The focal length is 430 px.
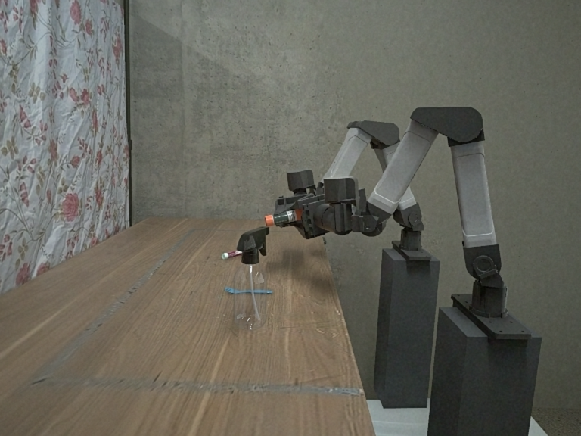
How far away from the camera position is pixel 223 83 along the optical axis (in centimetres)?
175.0

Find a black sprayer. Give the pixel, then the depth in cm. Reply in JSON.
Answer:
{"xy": [250, 253], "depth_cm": 76.1}

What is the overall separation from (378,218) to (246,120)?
1.061 m

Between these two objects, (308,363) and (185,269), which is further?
(185,269)

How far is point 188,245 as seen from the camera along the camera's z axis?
4.535 feet

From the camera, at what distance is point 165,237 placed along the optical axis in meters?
1.487

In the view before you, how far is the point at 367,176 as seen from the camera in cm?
181.3

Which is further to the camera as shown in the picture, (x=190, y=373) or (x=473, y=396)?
(x=473, y=396)

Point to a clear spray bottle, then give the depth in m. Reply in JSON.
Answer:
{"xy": [249, 281], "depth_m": 0.754}

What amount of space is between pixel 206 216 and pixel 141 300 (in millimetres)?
954

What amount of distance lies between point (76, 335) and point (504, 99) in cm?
173.8

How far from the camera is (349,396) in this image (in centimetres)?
59.2

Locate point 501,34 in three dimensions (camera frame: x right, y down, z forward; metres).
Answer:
(0.835, -0.727, 1.703)

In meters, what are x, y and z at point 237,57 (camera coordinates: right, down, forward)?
(-0.215, -0.647, 1.731)

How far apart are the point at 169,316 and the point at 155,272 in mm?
291

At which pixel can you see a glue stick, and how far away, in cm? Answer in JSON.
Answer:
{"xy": [271, 221], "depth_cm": 105.0}

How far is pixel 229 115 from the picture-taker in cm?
177.3

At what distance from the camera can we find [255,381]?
0.621 m

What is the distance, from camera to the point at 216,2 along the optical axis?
66.69 inches

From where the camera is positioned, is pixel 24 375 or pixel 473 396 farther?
pixel 473 396
